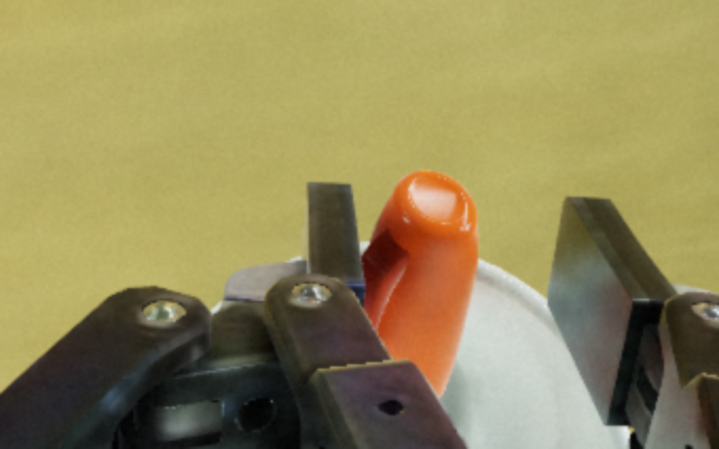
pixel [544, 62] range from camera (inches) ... 10.9
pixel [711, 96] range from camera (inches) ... 11.1
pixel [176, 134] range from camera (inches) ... 10.5
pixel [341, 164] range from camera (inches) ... 10.7
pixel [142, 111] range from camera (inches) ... 10.5
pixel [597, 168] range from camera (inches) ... 11.0
